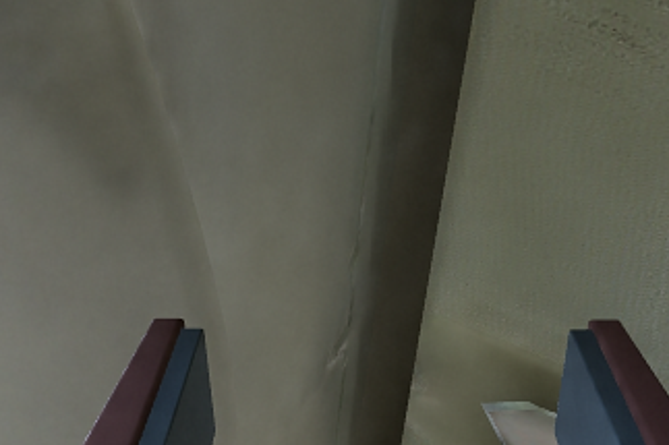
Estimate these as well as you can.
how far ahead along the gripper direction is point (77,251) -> 0.9 inches
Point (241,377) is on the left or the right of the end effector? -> Left
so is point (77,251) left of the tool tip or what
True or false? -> True
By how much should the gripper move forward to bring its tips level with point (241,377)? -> 3.8 inches
